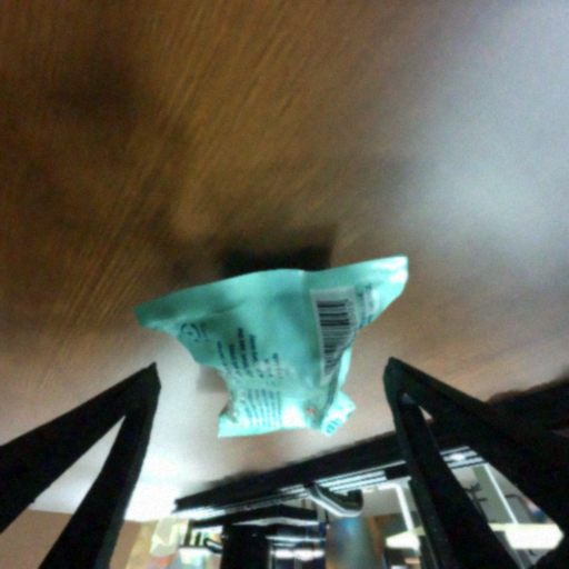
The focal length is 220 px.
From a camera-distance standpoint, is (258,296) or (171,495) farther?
(171,495)

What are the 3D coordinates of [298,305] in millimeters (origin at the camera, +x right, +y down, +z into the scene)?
(4, 6, 66)

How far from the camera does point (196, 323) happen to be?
0.232ft

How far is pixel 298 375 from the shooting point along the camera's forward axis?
0.07 m

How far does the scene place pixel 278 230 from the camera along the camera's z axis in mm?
83

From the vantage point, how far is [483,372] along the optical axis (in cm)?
14.0

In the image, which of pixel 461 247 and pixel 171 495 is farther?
pixel 171 495

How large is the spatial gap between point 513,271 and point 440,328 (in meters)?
0.04

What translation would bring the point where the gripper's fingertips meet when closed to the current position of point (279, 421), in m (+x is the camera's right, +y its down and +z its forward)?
(0.002, 0.033, 0.018)

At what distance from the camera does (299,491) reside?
26.6 cm

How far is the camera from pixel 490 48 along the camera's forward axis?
2.11 inches

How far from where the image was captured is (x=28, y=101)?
0.06 metres

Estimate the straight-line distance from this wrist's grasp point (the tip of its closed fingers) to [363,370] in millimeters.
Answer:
72

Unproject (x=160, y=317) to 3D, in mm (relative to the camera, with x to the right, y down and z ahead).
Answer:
(-39, 10, 69)

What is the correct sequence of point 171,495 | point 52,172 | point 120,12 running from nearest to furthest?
1. point 120,12
2. point 52,172
3. point 171,495

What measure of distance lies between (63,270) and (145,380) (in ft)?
0.20

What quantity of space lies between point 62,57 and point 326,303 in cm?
9.3

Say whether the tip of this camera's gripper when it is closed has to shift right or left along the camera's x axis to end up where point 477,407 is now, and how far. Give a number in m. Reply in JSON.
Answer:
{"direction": "right", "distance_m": 0.055}

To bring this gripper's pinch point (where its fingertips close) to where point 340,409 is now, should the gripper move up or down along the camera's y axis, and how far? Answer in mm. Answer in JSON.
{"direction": "down", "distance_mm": 27}

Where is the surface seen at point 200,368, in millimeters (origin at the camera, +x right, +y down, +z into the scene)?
(-53, 53, 141)

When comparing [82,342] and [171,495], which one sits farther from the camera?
[171,495]

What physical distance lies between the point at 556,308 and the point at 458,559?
11.4 centimetres

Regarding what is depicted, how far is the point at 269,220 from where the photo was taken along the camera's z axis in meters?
0.08

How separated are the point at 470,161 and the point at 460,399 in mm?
71

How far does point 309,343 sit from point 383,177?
58 mm

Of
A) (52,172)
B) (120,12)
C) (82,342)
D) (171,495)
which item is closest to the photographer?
(120,12)

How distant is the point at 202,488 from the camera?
351mm
